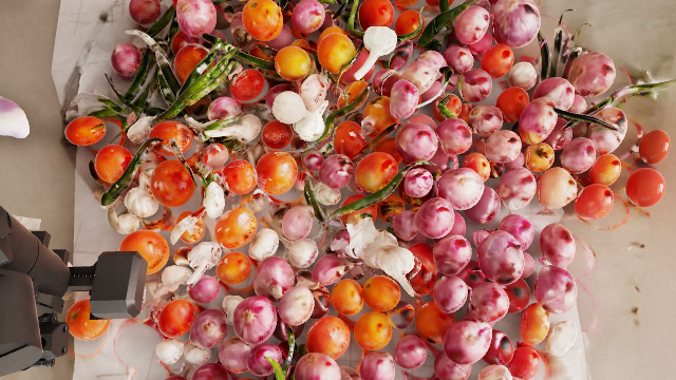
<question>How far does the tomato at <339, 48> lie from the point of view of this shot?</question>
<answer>0.646 m</answer>
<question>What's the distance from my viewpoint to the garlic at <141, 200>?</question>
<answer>0.653 m</answer>
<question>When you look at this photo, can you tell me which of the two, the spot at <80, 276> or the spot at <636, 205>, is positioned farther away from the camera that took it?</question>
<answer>the spot at <636, 205></answer>
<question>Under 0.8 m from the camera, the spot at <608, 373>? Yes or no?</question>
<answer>yes</answer>
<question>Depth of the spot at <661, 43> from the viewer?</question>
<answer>0.722 m</answer>
